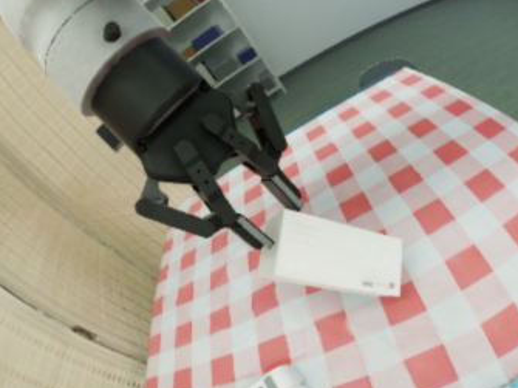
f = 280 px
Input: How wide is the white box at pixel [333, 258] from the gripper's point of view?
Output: Roughly 5.7 centimeters
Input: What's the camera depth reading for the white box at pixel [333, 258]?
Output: Roughly 22.7 centimeters
